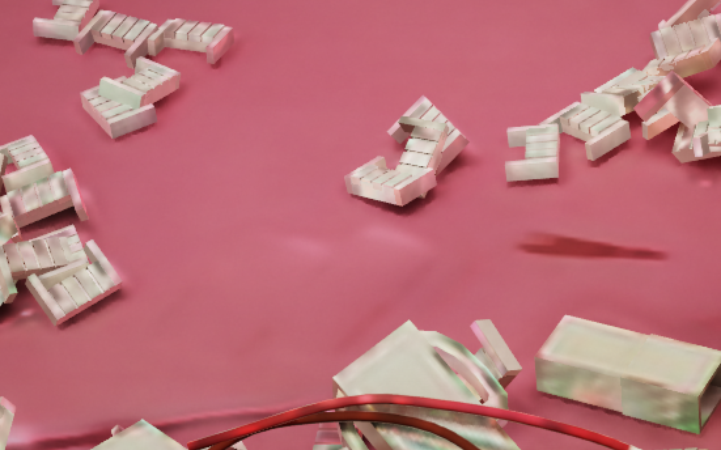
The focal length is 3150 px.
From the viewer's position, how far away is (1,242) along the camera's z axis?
0.452 m

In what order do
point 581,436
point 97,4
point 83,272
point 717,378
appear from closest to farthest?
point 581,436
point 717,378
point 83,272
point 97,4

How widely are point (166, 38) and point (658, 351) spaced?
118mm

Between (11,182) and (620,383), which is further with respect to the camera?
(11,182)

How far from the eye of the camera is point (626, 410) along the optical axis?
0.417 meters

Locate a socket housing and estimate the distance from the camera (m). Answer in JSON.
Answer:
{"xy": [650, 361], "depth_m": 0.416}

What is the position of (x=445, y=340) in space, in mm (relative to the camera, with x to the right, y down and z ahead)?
(11, 15, 402)

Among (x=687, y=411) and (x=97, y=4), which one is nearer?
(x=687, y=411)

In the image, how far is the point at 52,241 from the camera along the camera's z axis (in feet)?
1.481

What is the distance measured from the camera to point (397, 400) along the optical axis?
0.395m

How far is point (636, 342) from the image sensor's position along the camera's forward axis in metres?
0.420

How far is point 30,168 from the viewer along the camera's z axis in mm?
470

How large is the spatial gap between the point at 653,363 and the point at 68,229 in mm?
93

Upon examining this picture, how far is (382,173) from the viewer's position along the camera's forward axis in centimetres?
46.1

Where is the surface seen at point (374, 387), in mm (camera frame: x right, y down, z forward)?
(2, 21, 398)

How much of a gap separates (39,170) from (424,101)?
58 mm

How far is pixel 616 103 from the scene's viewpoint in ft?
1.530

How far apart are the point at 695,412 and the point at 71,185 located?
105 millimetres
